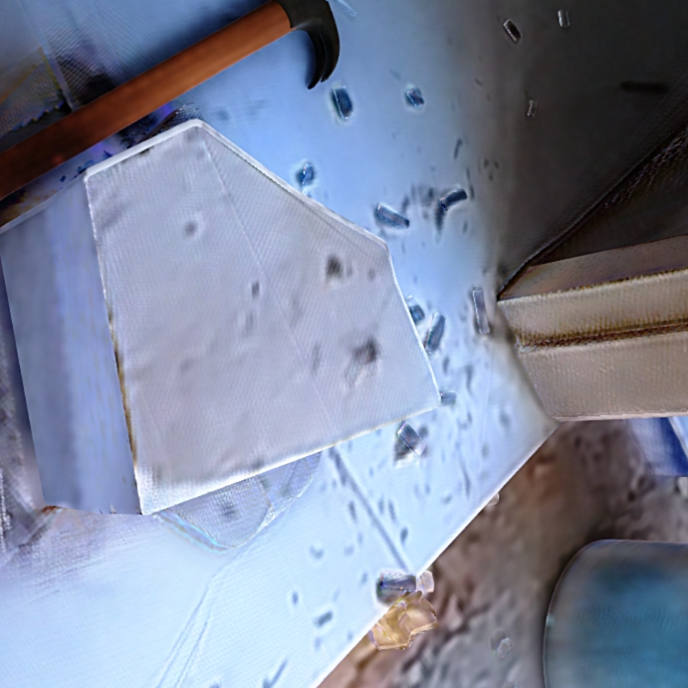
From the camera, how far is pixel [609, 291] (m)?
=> 0.679 metres.
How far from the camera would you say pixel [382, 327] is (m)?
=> 0.510 metres.
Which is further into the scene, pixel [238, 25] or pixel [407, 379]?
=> Pixel [238, 25].
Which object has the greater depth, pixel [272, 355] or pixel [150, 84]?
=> Pixel [150, 84].
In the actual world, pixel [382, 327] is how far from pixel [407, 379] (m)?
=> 0.030 metres.
